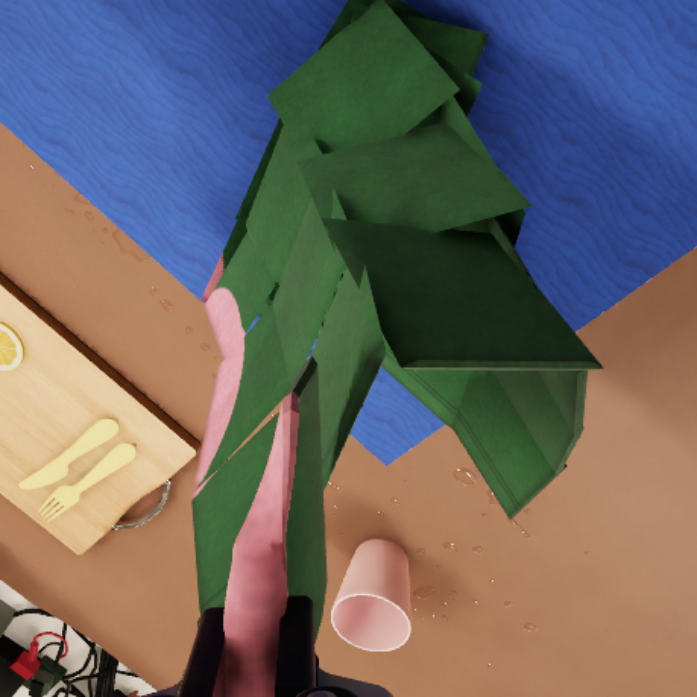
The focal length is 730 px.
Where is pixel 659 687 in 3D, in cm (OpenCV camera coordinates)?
(32.5, 35.4, 81.5)

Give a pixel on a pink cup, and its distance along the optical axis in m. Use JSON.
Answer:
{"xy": [374, 592], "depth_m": 0.705}

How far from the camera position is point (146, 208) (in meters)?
0.520

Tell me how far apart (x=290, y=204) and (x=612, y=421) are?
40.9cm

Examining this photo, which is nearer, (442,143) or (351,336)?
(351,336)

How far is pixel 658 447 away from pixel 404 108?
447 millimetres

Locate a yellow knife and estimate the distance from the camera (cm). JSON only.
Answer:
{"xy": [104, 427], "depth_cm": 74.3}

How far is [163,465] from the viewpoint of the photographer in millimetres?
764

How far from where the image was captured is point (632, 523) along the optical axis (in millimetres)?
717

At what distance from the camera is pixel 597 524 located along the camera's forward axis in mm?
725

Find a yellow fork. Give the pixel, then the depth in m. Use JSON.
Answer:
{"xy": [70, 497], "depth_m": 0.807}

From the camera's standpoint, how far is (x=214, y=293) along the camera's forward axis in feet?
1.536

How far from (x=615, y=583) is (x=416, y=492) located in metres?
0.215

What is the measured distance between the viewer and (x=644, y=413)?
658mm

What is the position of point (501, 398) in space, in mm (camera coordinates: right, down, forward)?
(89, 29, 439)

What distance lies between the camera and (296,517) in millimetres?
185

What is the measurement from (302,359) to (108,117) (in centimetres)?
28.4

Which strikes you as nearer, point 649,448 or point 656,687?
point 649,448

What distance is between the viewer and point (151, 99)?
1.573ft

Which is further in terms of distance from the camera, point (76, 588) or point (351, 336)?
point (76, 588)
